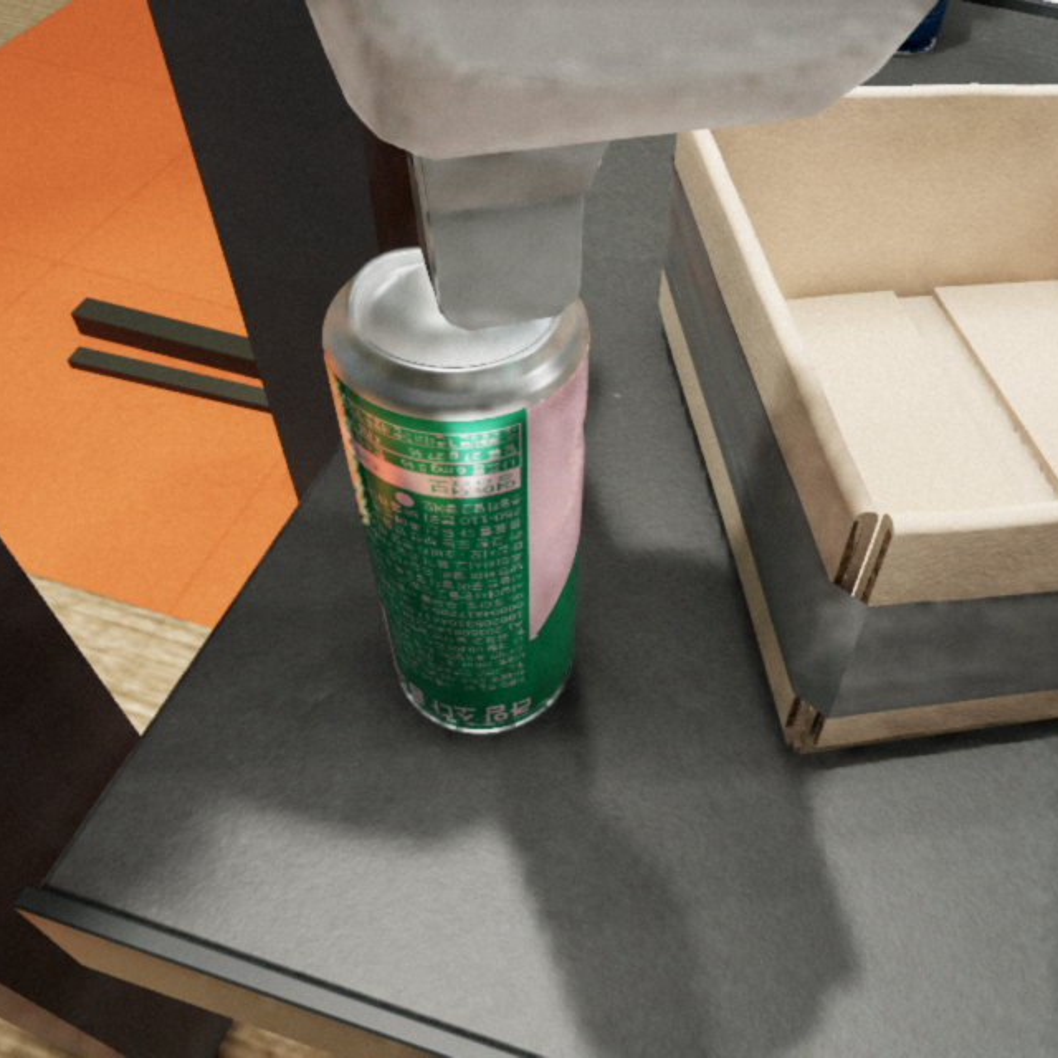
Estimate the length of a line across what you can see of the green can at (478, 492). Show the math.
Actual size ~ 4.9 cm
Opposite edges: (353, 487), (581, 497)
Size in the image = sqrt((581 - 353)**2 + (497 - 487)**2) = 228 px
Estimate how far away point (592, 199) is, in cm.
44.3
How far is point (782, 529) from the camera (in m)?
0.252
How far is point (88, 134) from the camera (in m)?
1.678
